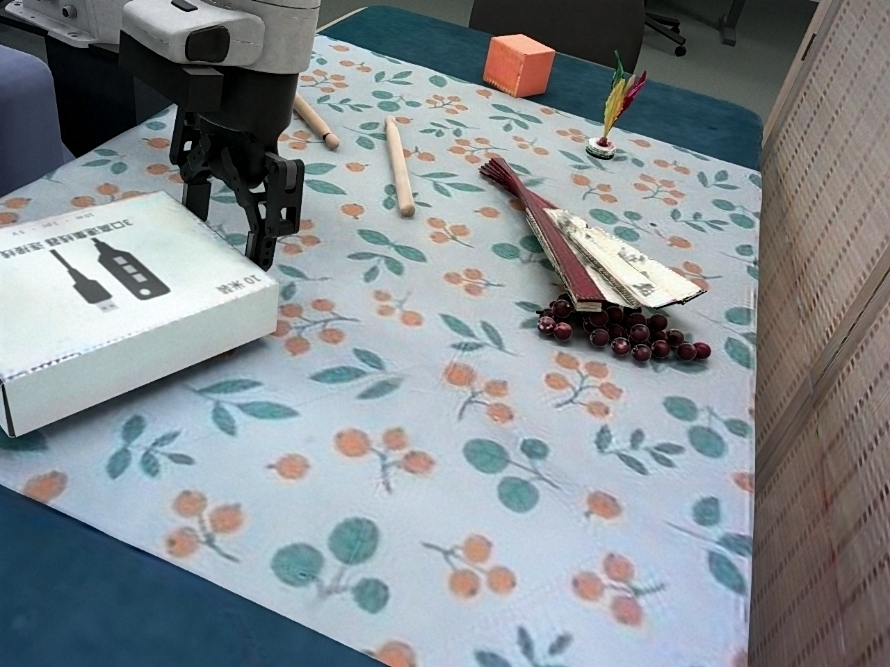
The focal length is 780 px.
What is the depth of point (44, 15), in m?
1.067
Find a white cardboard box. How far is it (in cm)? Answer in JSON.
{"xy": [138, 287], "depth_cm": 56.4}
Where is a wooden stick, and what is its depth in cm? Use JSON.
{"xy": [400, 164], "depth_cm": 89.7}
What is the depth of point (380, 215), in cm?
83.1
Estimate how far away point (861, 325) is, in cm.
93.0
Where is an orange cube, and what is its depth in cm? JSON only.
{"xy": [529, 76], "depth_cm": 116.3}
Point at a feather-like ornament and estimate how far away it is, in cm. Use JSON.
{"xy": [603, 151], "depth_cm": 104.2}
